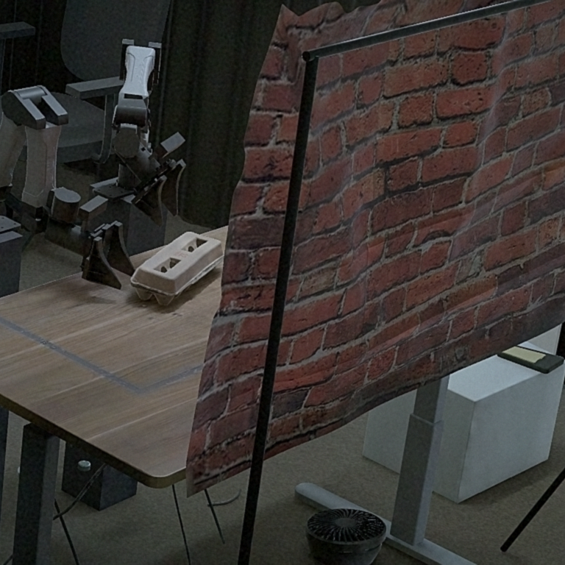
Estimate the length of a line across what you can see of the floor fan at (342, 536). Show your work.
Actual span ≈ 20.3 cm
Edges: (306, 536), (386, 536)
Span in pixels = 386 - 306 = 80 px
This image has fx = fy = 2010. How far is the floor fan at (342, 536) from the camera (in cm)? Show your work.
Distance = focal length · actual span / span in pixels = 2010 · 20.3 / 80 = 510.0 cm
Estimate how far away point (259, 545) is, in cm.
515.7
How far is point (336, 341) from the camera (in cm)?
389.9
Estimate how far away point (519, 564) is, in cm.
522.9
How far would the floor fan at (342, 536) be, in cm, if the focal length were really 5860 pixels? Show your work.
Distance = focal length · actual span / span in pixels = 5860 · 20.3 / 80 = 1487.0 cm
